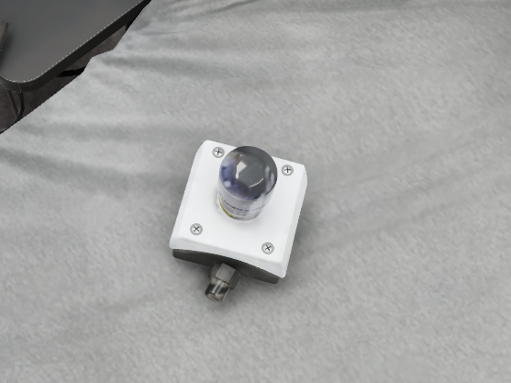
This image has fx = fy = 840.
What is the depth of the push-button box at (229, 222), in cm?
55.5
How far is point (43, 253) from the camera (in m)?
0.59
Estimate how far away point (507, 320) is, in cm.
59.4
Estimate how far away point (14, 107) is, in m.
1.23
